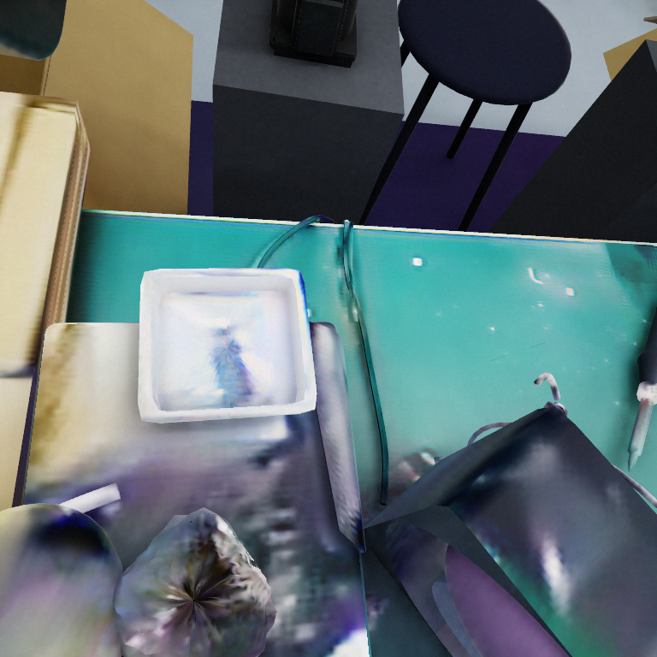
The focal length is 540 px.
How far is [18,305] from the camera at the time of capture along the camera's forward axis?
0.25m

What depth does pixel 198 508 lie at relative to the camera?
182 mm

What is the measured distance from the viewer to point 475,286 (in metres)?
0.35

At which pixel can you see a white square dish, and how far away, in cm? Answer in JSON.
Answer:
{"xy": [247, 314], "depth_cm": 21.2}

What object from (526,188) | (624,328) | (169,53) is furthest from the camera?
(169,53)

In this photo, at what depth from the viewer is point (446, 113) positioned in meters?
1.44

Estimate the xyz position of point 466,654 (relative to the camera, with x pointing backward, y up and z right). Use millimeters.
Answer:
(-255, -155, 65)

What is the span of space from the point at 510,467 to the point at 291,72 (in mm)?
331

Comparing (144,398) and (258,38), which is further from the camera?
(258,38)

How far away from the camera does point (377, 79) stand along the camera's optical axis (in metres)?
0.41

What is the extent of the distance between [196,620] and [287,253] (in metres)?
0.22

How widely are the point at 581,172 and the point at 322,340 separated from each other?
19.14 inches

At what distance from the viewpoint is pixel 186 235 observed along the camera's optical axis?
1.057ft

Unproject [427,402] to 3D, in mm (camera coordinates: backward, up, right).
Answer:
(-309, -42, 57)

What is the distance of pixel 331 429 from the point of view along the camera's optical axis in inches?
7.80

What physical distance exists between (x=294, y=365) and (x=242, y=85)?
258mm

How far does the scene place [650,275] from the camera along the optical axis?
38.0cm

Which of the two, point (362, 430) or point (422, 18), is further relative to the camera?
point (422, 18)
